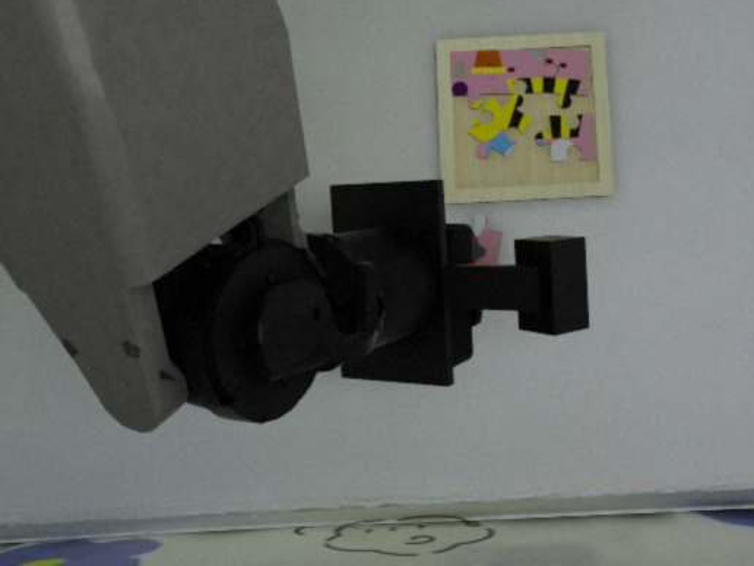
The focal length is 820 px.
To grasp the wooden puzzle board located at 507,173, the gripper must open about 0.108 m.
